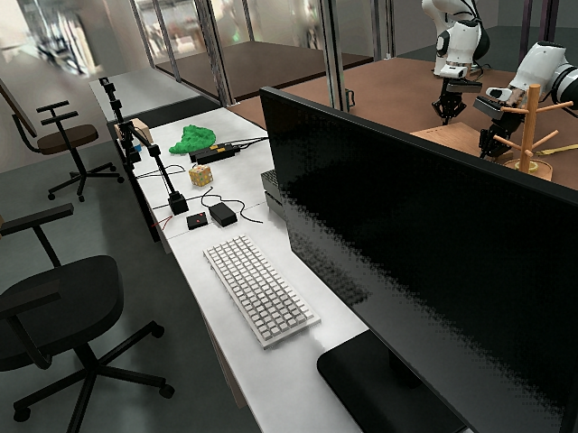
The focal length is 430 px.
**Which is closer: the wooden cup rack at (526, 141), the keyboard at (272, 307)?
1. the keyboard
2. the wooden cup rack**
1. the keyboard

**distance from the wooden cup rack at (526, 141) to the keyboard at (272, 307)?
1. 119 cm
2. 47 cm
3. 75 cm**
3. 75 cm

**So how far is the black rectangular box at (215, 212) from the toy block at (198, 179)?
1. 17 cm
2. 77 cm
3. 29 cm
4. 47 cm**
3. 29 cm

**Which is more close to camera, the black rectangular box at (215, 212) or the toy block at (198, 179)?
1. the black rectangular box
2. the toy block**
1. the black rectangular box

